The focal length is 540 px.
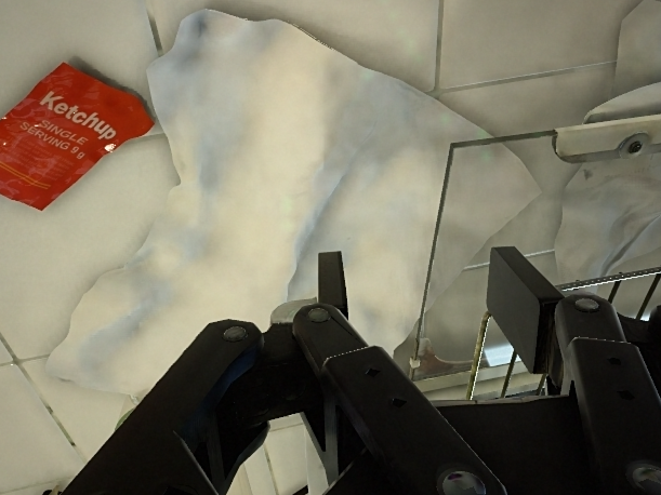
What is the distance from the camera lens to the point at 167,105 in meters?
0.209

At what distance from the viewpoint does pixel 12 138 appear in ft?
0.672

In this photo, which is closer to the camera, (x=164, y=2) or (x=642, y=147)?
(x=164, y=2)

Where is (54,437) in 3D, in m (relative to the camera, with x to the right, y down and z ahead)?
(-0.164, 0.113, 0.321)

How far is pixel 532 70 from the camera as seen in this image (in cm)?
24.1

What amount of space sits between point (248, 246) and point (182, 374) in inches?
5.95

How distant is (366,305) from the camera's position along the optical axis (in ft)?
0.959

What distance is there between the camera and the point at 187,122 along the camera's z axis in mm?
215

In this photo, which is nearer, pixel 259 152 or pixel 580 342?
pixel 580 342

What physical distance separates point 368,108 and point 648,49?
0.442 ft

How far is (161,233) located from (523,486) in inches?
7.88

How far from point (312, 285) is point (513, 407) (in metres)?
0.194

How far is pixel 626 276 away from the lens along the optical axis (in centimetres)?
22.9

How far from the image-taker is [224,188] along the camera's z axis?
23.9cm

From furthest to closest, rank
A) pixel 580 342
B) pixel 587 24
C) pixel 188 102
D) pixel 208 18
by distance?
pixel 587 24 > pixel 188 102 > pixel 208 18 > pixel 580 342

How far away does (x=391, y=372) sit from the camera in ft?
0.306

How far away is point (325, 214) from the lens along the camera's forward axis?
262 mm

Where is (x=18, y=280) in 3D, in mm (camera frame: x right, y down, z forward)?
(-144, 15, 250)

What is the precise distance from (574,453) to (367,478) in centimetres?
3.3

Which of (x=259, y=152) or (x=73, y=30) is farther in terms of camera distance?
(x=259, y=152)

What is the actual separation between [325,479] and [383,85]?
0.195 m

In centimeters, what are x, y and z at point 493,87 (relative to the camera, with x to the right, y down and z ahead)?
(7.4, -7.2, 24.2)

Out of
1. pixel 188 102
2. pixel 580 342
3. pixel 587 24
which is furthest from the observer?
pixel 587 24
